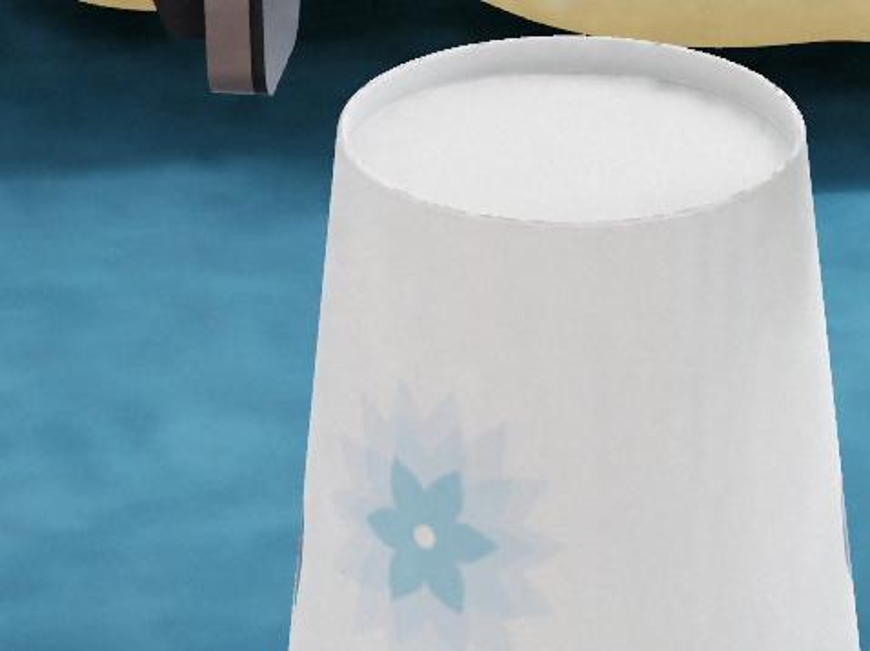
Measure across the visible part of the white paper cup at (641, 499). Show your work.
True size ≈ 6.2 cm
Endpoints: (306, 458), (845, 524)
Apparent size = √((845 − 306)² + (524 − 458)²) = 543 px
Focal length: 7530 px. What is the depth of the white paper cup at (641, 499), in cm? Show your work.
Depth = focal length × true size ÷ apparent size = 7530 × 6.2 ÷ 543 = 86.0 cm
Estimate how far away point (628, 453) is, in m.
0.84
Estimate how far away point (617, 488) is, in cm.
84.4
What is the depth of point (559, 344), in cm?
83.6
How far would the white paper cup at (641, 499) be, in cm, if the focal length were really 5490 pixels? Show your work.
Depth = focal length × true size ÷ apparent size = 5490 × 6.2 ÷ 543 = 62.7 cm
